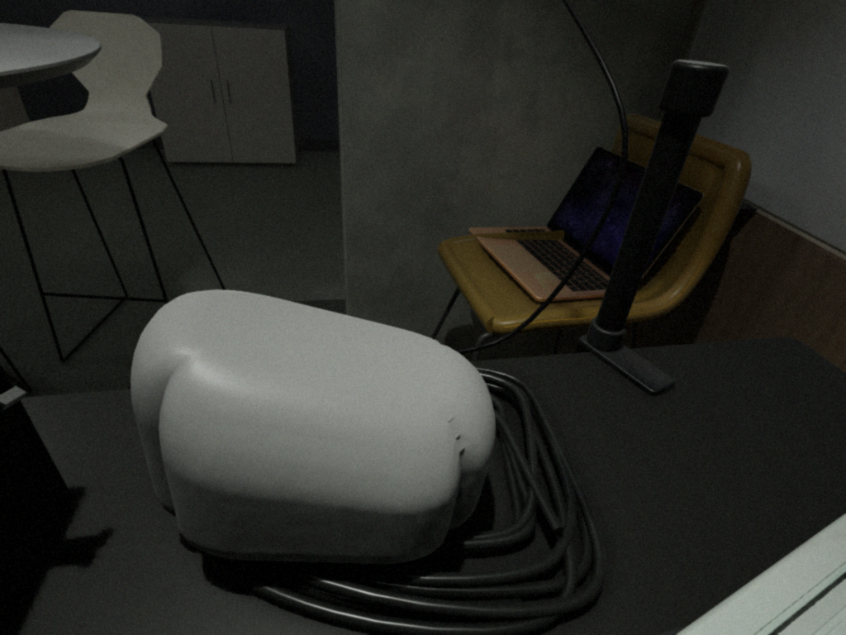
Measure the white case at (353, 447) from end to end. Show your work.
Physical span ≈ 14.6 cm
Edges: (132, 404), (485, 474)
Span in pixels = √((485 - 132)² + (474 - 404)²) = 360 px
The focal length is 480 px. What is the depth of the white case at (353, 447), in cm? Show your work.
Depth = focal length · physical span / span in pixels = 480 · 14.6 / 360 = 19.5 cm
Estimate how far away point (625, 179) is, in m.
0.98
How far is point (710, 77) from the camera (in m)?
0.28
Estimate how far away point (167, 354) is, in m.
0.18
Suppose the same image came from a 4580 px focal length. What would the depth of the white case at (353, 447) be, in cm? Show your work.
Depth = focal length · physical span / span in pixels = 4580 · 14.6 / 360 = 185.7 cm
